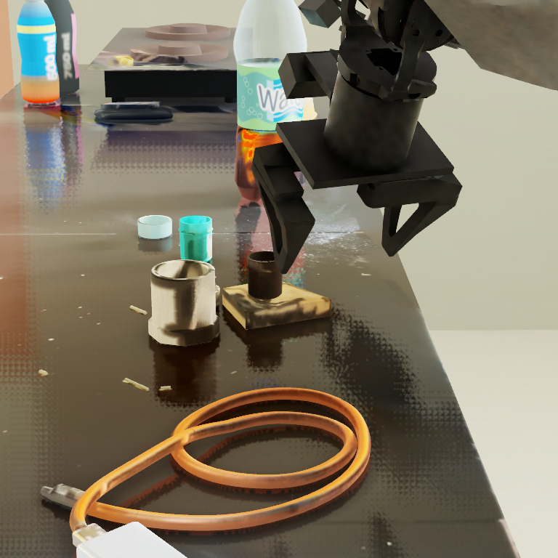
the pipe fitting at (168, 325)-to-blue bottle at (38, 35) depth gap = 99.0 cm
the wooden block at (297, 308) depth estimate = 99.2 cm
depth at the orange cable at (174, 443) = 74.3 cm
